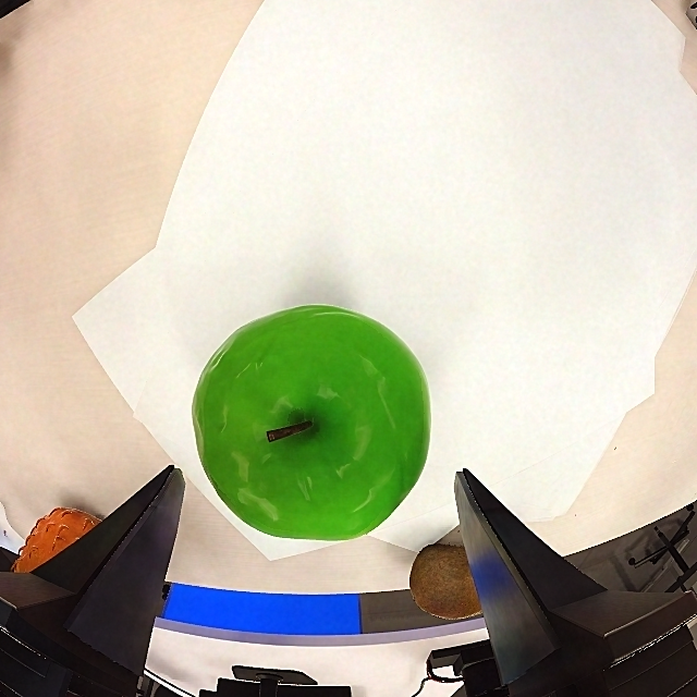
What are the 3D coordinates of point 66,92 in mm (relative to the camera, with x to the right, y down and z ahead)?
(-139, -127, 102)

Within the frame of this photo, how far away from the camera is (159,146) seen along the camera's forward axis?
121 mm

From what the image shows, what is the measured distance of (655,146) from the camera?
0.388 ft

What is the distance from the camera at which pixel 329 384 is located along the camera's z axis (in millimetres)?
93

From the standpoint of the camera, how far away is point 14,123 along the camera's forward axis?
0.337 feet

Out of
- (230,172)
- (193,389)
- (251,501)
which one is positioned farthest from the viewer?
(193,389)

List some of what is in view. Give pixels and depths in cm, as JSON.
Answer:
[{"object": "green apple", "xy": [323, 406], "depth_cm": 9.6}, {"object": "white paper sheets", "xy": [151, 306], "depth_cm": 14.8}]

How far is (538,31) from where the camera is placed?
10.0cm

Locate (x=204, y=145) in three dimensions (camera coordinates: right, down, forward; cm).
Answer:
(-6.0, -8.4, 12.2)

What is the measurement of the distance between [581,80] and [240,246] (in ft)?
0.592

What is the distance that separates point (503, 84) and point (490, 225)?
0.066 m

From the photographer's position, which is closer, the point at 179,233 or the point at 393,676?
the point at 179,233

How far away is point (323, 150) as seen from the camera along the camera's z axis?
4.95 inches

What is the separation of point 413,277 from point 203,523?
0.675 ft

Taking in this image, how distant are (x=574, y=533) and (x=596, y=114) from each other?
1.015 feet

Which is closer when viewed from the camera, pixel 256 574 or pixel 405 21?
pixel 405 21

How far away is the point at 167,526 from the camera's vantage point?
3.39 inches

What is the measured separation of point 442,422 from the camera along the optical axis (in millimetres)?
177
